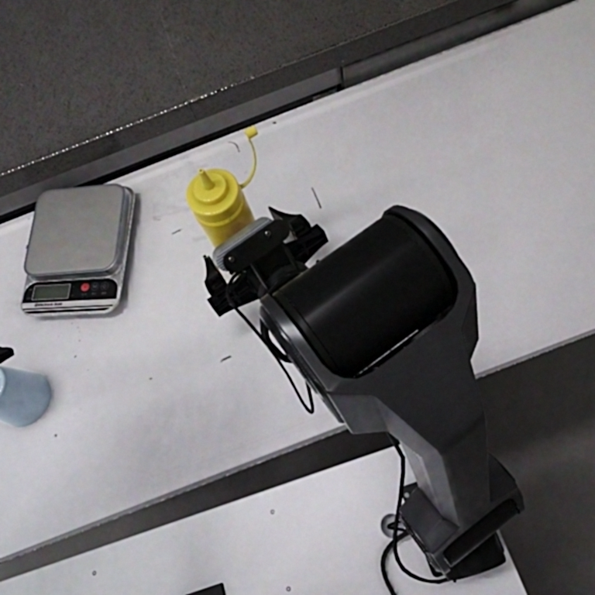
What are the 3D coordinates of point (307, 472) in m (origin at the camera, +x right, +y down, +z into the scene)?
(0.027, 0.444, 1.322)

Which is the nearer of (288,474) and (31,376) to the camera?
(31,376)

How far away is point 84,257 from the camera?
72.4cm

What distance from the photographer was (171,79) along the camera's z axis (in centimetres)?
74.5

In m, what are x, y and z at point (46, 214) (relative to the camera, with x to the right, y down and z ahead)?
(-0.367, -0.122, 0.761)

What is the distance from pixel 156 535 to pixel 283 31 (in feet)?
2.266

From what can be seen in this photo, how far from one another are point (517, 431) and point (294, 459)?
0.561m

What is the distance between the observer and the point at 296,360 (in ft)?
0.805

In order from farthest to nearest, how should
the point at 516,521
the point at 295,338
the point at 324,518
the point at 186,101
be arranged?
1. the point at 516,521
2. the point at 186,101
3. the point at 324,518
4. the point at 295,338

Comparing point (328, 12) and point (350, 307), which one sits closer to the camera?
point (350, 307)

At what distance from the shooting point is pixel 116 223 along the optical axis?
2.421 feet

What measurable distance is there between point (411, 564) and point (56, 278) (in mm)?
583

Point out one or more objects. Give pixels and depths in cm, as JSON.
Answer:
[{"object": "silver electronic scale", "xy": [66, 242], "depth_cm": 73.8}]

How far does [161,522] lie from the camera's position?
1.331 meters

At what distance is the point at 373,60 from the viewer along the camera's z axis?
31.52 inches

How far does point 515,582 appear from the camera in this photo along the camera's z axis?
53.9 cm

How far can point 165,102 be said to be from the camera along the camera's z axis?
0.730 meters

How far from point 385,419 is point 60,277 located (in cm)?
60.0
